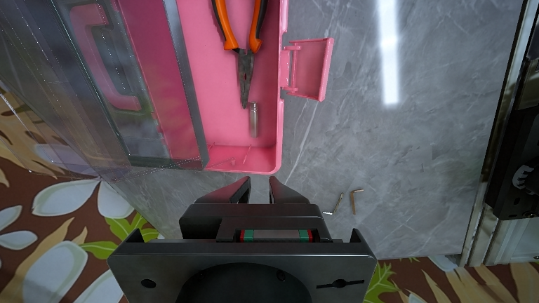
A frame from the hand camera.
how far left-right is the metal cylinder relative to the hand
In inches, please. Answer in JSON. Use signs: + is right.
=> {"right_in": -0.6}
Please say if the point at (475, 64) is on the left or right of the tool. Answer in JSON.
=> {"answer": "right"}
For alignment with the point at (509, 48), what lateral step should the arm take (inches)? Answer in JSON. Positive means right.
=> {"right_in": 11.3}
